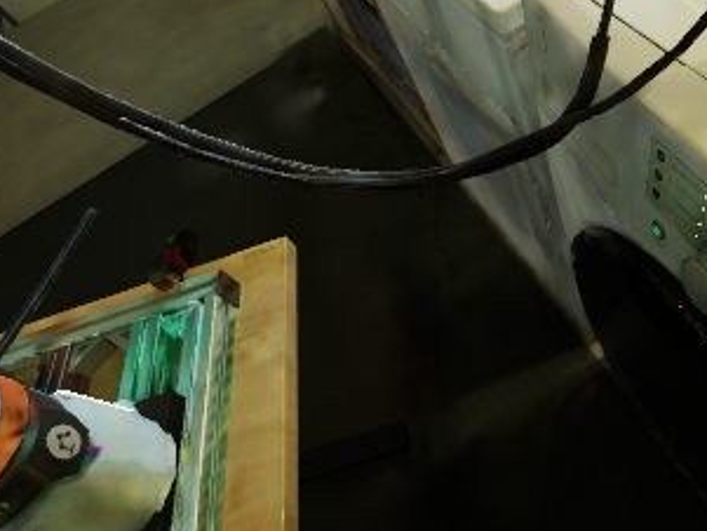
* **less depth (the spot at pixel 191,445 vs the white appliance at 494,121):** The spot at pixel 191,445
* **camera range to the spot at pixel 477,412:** 1.33 metres
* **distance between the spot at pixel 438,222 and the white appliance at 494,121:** 0.82 metres
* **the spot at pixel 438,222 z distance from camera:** 1.73 metres
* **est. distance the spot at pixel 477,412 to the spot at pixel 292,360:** 0.76 metres
